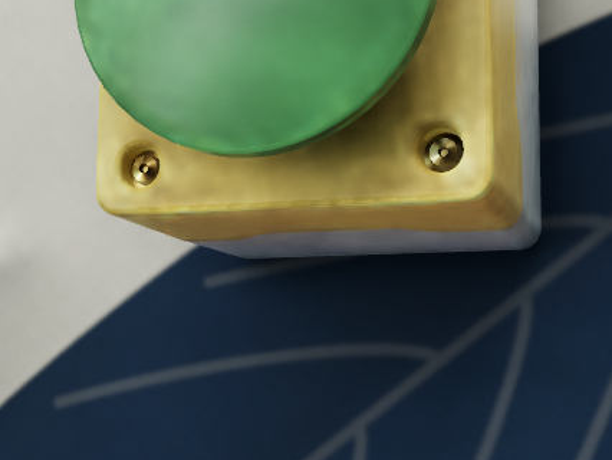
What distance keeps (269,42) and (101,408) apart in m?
0.126

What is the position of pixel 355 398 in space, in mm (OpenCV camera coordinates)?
(11, 36, 272)

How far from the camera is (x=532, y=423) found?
0.851 ft

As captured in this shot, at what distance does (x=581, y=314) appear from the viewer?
0.852ft

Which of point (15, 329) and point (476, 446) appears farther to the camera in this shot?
point (15, 329)

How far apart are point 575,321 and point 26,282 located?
0.128 metres

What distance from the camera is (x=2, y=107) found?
0.309 metres

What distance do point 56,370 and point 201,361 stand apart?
3.6 centimetres

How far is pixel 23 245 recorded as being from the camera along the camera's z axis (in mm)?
302

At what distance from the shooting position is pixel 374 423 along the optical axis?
10.62 inches

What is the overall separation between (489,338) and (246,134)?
0.093 meters

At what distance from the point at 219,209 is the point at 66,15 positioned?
4.32 inches

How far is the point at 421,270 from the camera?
10.69 inches

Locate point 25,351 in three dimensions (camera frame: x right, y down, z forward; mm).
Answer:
(-65, 28, 298)

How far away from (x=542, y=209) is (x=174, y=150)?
85mm

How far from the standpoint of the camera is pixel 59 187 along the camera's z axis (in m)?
0.301

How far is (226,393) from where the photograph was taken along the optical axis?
28.1 cm

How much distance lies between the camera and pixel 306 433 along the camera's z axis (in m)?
0.274

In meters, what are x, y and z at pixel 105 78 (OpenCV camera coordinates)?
(-0.032, -0.024, 0.204)
